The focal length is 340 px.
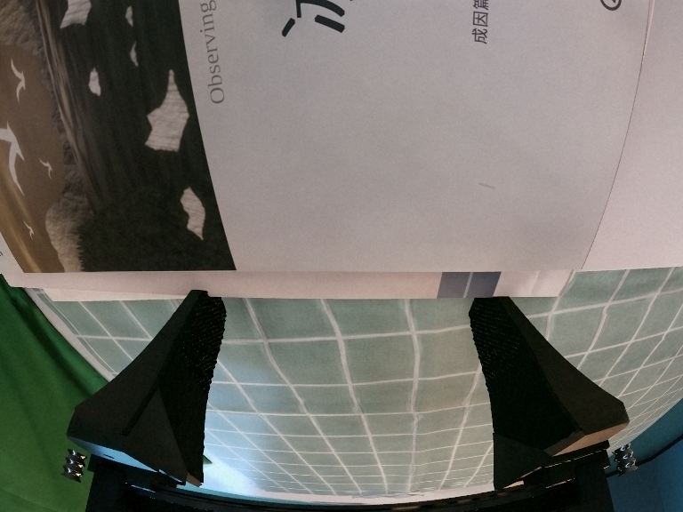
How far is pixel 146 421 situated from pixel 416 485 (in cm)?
43.4

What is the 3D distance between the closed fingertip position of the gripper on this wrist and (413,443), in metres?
0.210

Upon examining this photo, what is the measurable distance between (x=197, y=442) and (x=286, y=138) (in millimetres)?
101

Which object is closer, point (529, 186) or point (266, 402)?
point (529, 186)

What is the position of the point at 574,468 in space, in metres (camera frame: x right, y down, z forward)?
(0.065, 0.060, 0.068)

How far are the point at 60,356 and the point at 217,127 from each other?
26.6 cm

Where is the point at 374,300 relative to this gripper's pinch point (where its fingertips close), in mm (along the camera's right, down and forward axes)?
(12, 2, 23)

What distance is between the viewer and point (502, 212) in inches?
3.01

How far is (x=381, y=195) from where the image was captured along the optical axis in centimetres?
7.7

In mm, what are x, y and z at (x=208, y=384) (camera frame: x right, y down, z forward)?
(-49, 48, 115)

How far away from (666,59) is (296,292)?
0.524 feet

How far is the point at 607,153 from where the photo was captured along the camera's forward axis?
0.064 m

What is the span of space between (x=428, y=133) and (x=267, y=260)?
5.2cm

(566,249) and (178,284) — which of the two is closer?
(566,249)

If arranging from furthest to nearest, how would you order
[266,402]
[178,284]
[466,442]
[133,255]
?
[466,442] → [266,402] → [178,284] → [133,255]

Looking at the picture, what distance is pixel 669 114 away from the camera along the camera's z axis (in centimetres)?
8.0

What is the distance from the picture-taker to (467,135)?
67mm

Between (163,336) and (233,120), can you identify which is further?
(163,336)

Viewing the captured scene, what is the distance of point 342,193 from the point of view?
77 mm

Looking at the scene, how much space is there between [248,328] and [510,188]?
5.55 inches

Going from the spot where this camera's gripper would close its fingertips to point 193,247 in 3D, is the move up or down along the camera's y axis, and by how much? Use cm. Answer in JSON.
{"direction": "up", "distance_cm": 2.0}

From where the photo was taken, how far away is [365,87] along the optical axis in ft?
0.205

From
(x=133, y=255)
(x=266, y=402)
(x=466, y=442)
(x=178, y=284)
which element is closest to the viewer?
(x=133, y=255)

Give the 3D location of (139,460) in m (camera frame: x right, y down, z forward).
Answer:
(-0.049, 0.049, 0.063)

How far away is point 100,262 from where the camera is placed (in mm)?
95

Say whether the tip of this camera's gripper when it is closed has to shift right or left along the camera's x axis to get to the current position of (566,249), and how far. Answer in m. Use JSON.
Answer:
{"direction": "right", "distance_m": 0.059}

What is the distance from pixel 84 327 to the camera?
0.190 m
